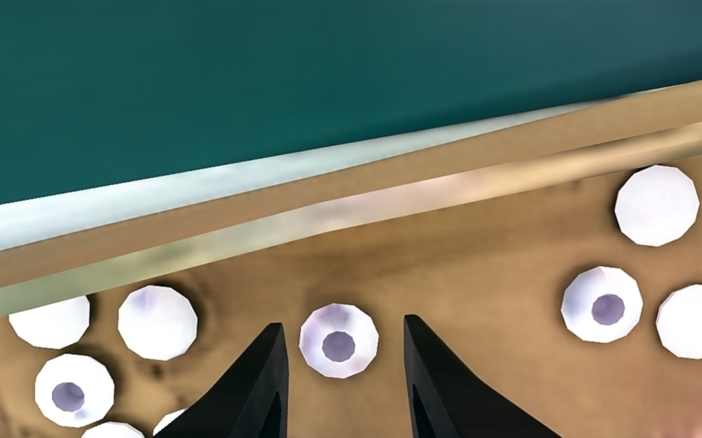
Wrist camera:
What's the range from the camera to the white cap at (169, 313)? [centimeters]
About 11.9 cm
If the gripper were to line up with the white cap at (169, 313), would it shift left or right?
Left
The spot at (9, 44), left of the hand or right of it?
Left
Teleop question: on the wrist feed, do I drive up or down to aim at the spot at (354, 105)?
Up
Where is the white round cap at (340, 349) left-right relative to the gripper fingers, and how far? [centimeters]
Left: 0.1 cm
